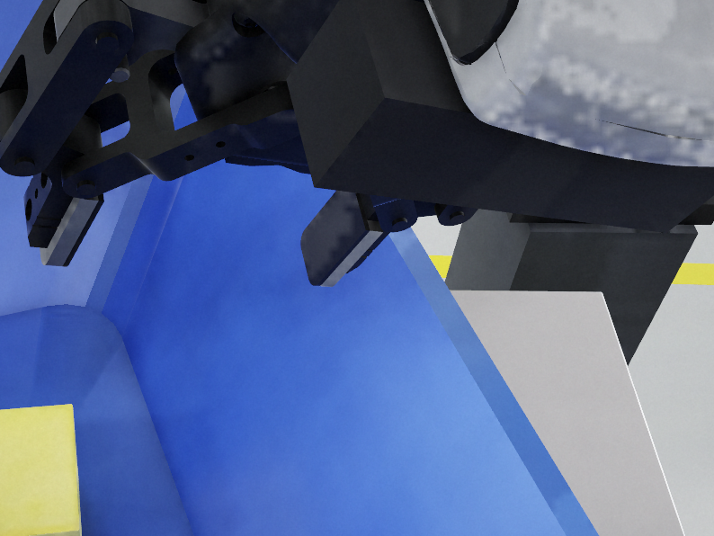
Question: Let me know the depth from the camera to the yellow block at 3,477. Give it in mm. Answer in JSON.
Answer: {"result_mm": 419}

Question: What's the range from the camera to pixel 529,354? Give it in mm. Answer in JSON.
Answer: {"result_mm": 757}

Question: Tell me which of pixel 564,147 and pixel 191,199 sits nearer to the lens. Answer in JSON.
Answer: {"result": "pixel 564,147"}

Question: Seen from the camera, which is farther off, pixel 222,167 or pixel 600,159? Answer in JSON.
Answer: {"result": "pixel 222,167"}

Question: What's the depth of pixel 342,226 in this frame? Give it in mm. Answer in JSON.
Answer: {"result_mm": 354}

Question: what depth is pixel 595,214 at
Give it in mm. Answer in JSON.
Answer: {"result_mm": 226}

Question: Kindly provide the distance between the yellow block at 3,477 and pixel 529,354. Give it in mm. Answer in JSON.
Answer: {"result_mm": 426}

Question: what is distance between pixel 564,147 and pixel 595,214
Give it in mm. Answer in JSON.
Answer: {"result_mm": 30}

